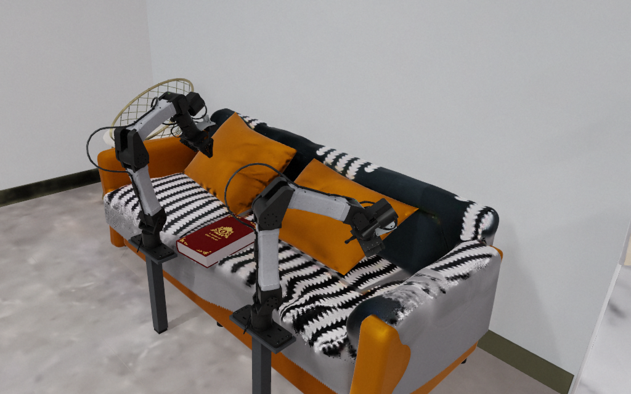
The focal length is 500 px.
- Find the depth of the wire chair located at [162, 83]. (Unit: m)
- 2.94m
- Find the depth of the red hardcover book located at [214, 247]. (Unit: m)
- 1.79m
- Find the depth of pixel [282, 144]. (Unit: m)
- 2.18m
- Find the depth of pixel [137, 191]. (Unit: m)
- 1.70m
